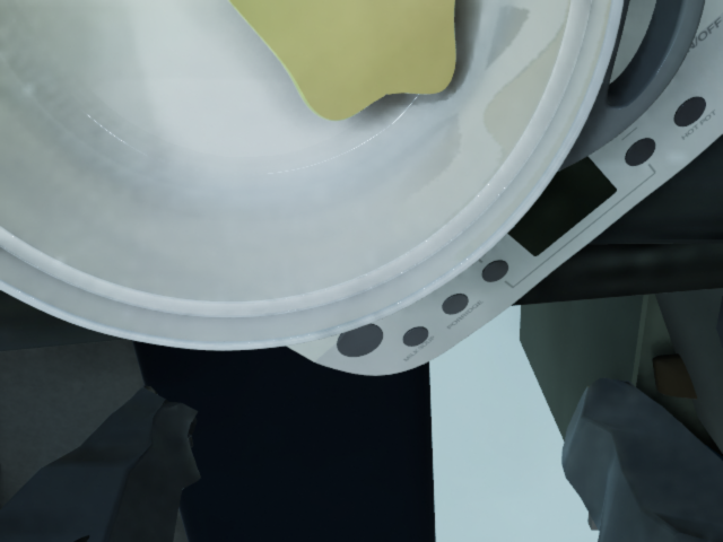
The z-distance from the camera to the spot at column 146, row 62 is 161 millimetres.
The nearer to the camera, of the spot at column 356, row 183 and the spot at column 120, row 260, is the spot at column 120, row 260.
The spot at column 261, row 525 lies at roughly 475 millimetres from the camera.
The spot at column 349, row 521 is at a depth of 479 millimetres.
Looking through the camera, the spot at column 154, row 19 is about 157 millimetres away.
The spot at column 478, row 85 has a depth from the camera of 155 millimetres.
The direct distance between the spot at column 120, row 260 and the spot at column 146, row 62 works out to 47 millimetres.
